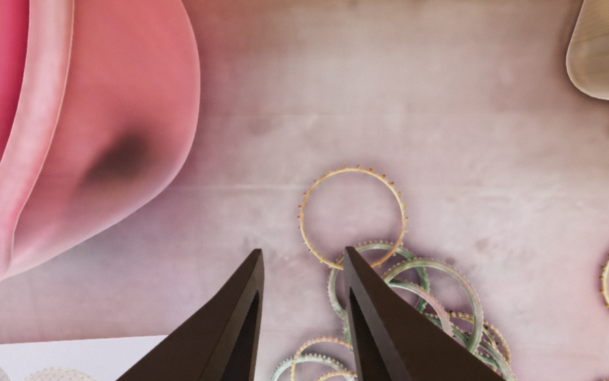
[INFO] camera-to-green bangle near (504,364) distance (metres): 0.14
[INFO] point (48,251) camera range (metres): 0.08
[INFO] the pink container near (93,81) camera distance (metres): 0.05
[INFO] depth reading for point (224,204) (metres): 0.15
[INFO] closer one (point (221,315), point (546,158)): point (221,315)
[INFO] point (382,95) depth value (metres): 0.13
